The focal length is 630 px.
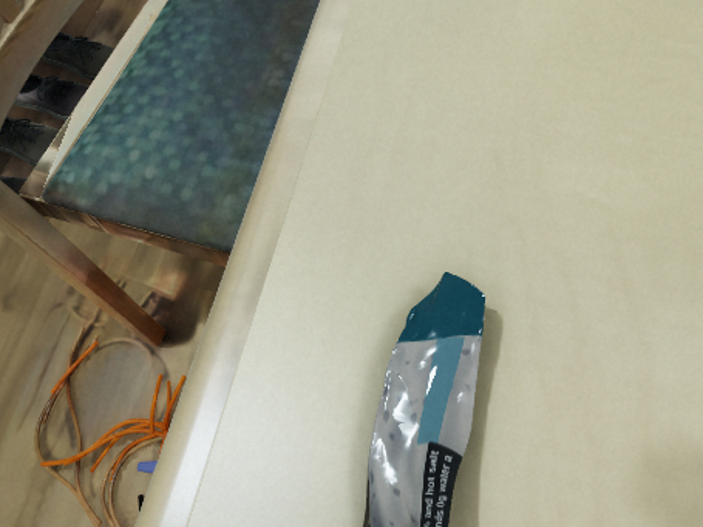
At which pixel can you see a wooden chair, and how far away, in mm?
(176, 81), 739 mm

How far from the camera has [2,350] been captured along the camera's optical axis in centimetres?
115.9

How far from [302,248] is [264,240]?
19mm

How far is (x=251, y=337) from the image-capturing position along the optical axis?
0.893 feet

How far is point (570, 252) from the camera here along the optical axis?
10.63 inches

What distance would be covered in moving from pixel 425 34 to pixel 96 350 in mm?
981

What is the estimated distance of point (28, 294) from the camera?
1204 millimetres

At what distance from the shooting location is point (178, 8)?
81.8 centimetres

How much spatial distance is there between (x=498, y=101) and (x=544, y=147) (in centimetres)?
3.5

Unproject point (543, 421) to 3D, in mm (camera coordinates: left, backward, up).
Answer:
(-71, -243, -58)

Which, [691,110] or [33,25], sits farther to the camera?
[33,25]

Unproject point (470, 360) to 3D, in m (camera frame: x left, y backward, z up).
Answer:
(-0.044, -0.240, -0.035)

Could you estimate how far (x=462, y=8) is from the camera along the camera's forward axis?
0.340 meters

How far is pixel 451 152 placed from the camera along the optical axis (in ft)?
0.984

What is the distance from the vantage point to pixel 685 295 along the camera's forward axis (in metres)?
0.256

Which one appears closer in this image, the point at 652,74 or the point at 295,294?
the point at 295,294

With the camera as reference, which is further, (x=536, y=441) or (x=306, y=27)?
(x=306, y=27)

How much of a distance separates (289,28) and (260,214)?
1.726 feet
